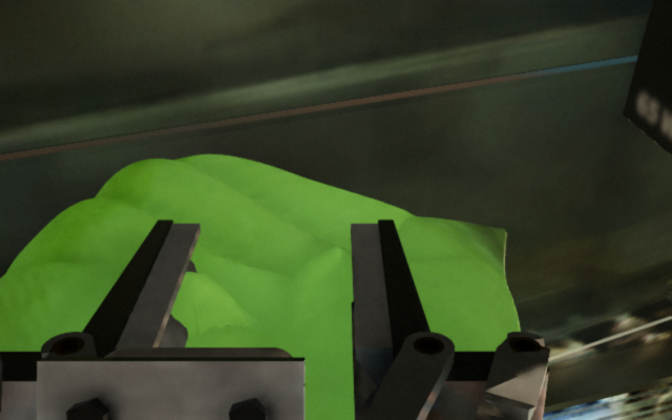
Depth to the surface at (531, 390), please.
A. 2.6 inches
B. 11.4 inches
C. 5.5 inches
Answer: C
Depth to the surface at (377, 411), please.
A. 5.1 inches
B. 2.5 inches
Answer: A
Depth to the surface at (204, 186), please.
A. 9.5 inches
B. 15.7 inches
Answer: A
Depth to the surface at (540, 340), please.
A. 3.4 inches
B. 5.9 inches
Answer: B
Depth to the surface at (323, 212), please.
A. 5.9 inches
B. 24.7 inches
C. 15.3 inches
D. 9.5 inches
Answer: D
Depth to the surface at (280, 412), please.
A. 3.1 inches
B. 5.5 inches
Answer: A
